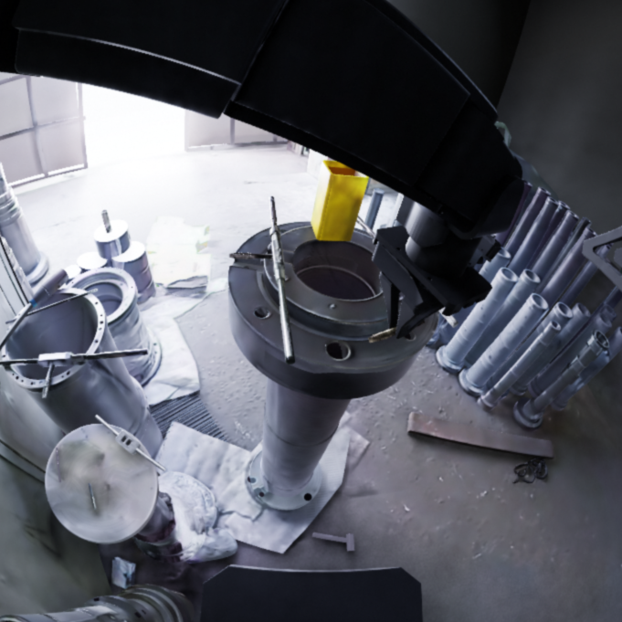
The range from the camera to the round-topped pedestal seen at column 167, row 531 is 663 millimeters.
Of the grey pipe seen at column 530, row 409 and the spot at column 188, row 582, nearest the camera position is the spot at column 188, row 582.
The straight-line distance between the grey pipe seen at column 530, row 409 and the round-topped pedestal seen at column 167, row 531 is 1631 millimeters.
